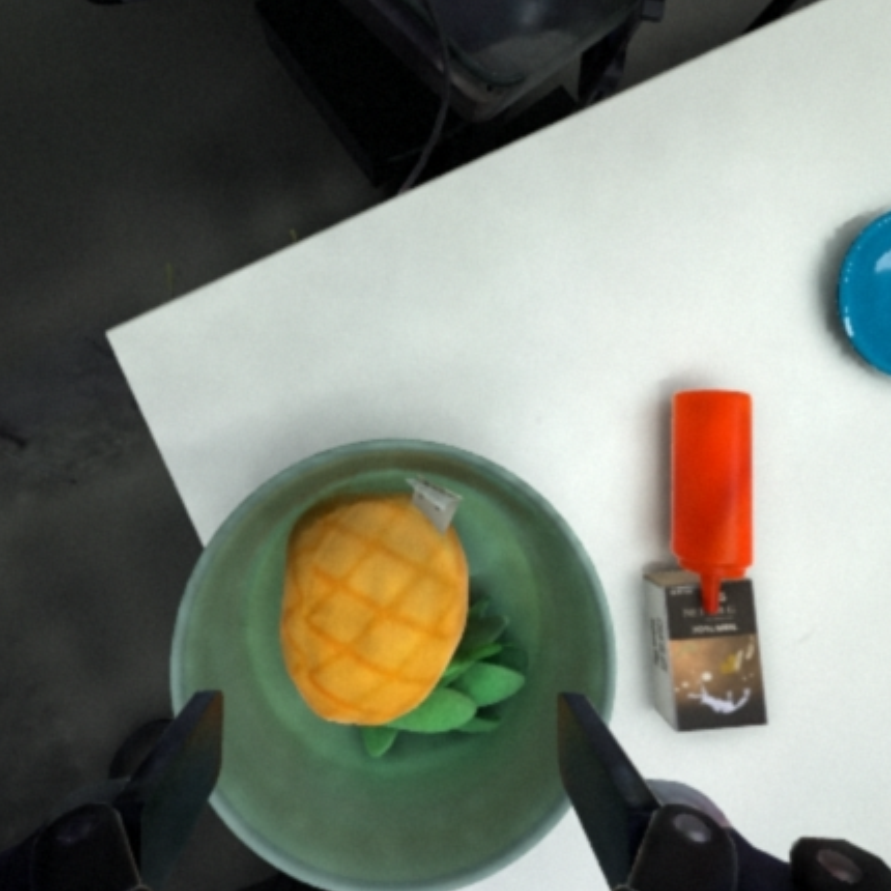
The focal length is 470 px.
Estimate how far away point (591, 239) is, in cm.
27.5
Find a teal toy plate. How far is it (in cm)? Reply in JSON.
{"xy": [871, 293], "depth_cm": 27.0}
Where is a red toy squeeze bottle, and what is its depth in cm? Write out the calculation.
Position in the image: (713, 417)
Opposite edges: (712, 389), (712, 612)
Apparent span = 612 - 389 = 223 px
Physical span ≈ 11.4 cm
Depth = focal length * physical span / apparent span = 470 * 11.4 / 223 = 24.0 cm
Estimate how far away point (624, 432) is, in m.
0.269
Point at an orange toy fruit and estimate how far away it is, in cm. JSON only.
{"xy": [355, 662], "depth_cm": 17.2}
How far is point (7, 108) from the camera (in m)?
1.056
